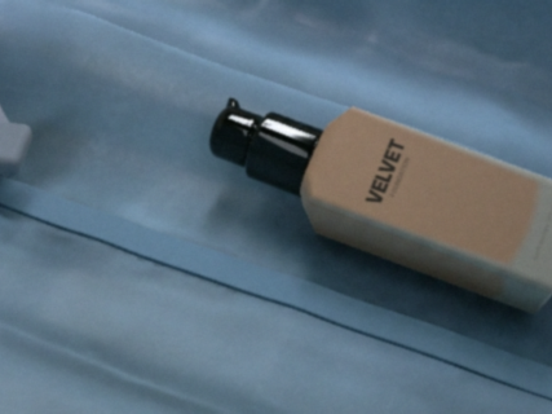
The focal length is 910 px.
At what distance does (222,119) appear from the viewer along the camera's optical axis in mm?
242

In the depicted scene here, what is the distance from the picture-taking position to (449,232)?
0.723ft

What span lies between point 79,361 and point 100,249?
0.170 feet

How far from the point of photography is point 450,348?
222 mm

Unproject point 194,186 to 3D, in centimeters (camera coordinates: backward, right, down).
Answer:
(-26.0, -2.3, -0.6)

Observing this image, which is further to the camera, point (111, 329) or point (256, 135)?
point (256, 135)

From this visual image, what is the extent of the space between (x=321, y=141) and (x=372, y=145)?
0.55 inches

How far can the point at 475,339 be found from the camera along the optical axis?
22.8cm

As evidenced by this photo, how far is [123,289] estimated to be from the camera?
225mm

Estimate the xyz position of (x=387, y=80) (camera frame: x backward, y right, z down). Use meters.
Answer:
(-0.331, 0.041, -0.046)

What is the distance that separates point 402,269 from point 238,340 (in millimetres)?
55

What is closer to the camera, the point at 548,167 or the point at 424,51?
the point at 548,167

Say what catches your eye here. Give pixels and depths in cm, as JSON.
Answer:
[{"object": "foundation bottle", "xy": [419, 202], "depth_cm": 22.3}]

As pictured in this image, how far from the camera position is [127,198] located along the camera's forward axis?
0.830ft

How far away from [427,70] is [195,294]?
0.161 metres

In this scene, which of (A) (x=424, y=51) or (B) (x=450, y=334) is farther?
(A) (x=424, y=51)

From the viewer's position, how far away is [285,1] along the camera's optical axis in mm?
366

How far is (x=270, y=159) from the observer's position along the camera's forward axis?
0.778ft
